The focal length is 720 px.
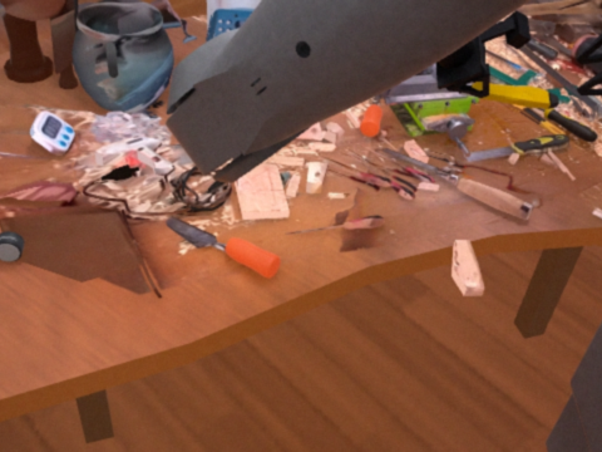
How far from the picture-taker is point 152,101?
49.87 inches

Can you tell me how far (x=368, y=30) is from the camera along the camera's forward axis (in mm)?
429

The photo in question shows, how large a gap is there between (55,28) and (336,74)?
0.899 meters

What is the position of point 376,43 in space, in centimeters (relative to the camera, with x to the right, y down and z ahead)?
(4.6, -11.0, 43.4)

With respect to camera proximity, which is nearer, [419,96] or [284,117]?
[284,117]

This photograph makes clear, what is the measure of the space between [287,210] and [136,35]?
1.254ft

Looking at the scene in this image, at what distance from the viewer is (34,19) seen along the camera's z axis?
1.192 meters

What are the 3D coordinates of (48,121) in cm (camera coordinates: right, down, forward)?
(-40.0, -16.6, 115.8)

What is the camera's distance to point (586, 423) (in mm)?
756

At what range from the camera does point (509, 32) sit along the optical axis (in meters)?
0.970

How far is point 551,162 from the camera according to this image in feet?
4.060

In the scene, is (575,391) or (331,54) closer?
(331,54)

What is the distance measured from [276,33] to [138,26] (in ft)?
2.982

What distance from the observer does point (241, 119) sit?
1.719ft

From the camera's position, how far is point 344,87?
46.8 cm

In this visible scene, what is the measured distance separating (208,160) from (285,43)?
14.7cm

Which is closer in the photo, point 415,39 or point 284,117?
point 415,39
